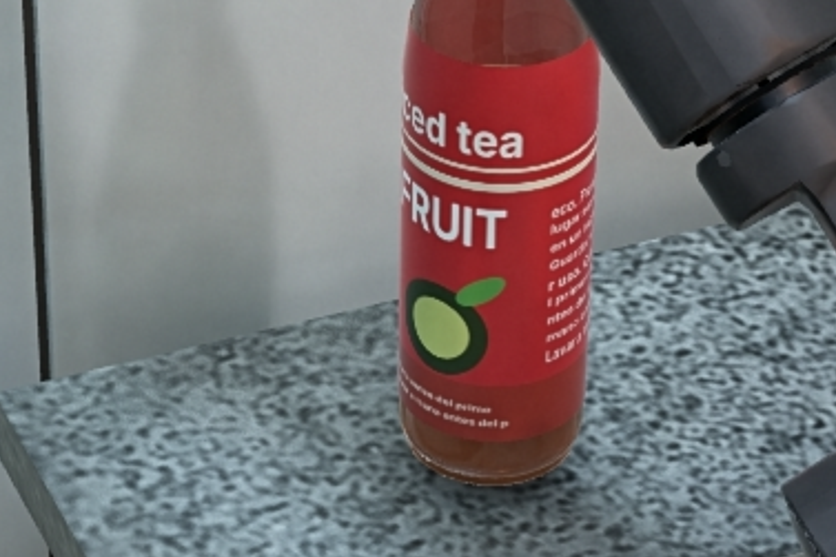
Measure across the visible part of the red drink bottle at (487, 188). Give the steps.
True span ≈ 6.0 cm
Edges: (401, 187), (593, 190)
Span in the image = sqrt((593 - 401)^2 + (190 - 187)^2) = 192 px
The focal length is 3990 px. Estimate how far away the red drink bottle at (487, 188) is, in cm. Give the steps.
Depth = focal length * true span / span in the image = 3990 * 6.0 / 192 = 124.7 cm
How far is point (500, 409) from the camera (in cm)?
127.5
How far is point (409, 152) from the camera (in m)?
1.24
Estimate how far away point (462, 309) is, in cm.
125.6
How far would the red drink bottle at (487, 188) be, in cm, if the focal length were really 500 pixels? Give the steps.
Depth = focal length * true span / span in the image = 500 * 6.0 / 192 = 15.6 cm
